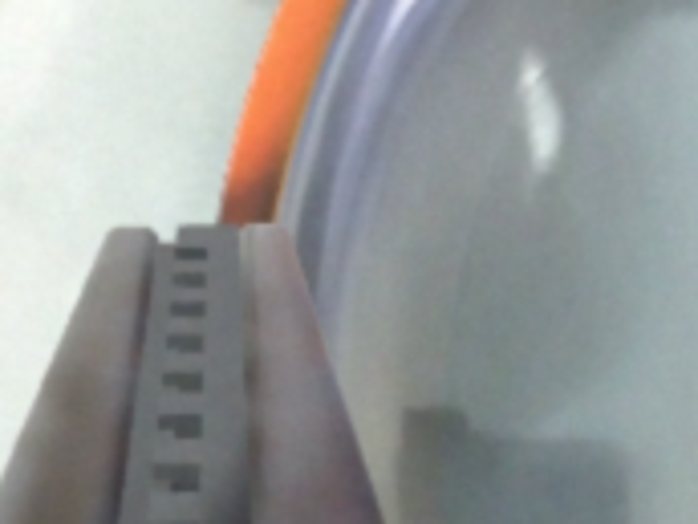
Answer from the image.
- The spot at 517,132 further away than the spot at 127,351?
A) Yes
B) No
- A)
- Along the viewing direction, how far away is the spot at 302,213?
A) 0.115m
B) 0.336m
C) 0.197m
- C)
- What's the depth to the spot at 541,18?
A) 0.224m
B) 0.129m
- A)
- What's the range from the camera to the spot at 472,148?
A) 0.132m
B) 0.222m
- B)
- I'm wondering how far the spot at 517,132 is from the spot at 541,18.
A) 0.011m
B) 0.023m
- B)
- what is distance of the spot at 432,229 to the camera
A) 0.106m
B) 0.221m
C) 0.462m
- B)
- How much distance separates the camera from the spot at 525,363?
A) 0.440m
B) 0.226m
- B)
- How far apart are the spot at 432,229 and the spot at 472,148 in real space, point to point (meters)?
- 0.019m
